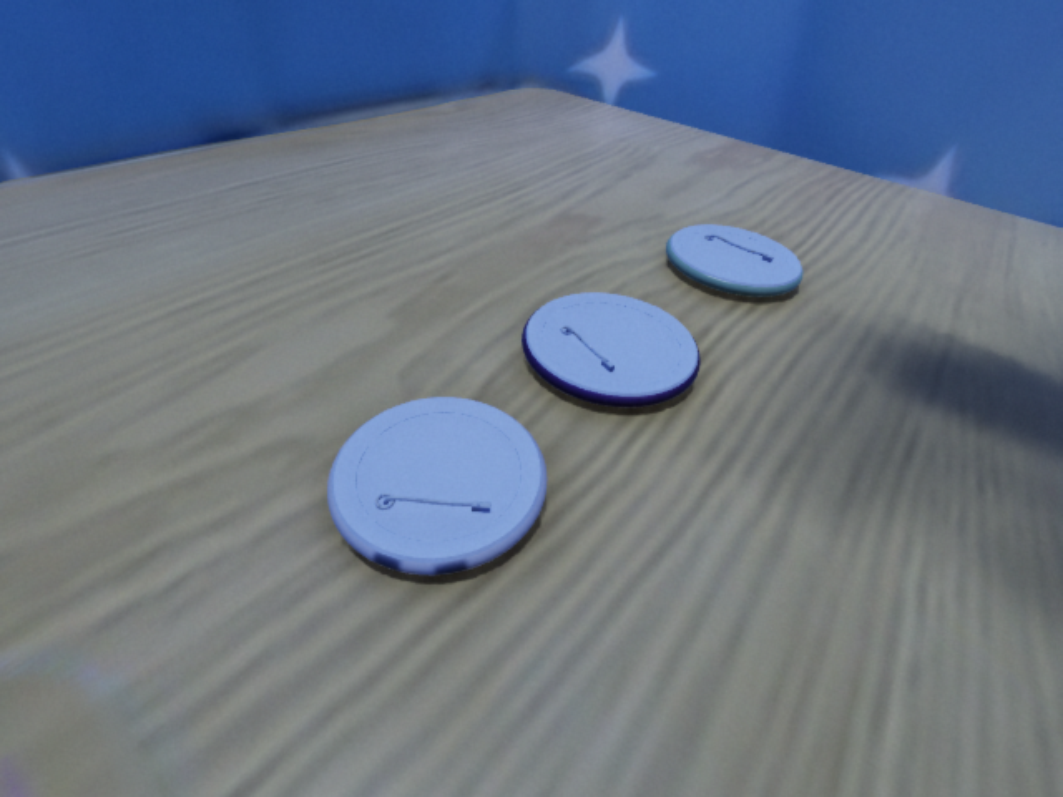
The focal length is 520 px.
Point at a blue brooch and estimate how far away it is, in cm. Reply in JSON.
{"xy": [739, 253], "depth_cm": 19.6}
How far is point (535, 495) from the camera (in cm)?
10.3
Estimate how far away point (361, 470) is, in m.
0.105
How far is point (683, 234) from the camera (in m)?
0.201
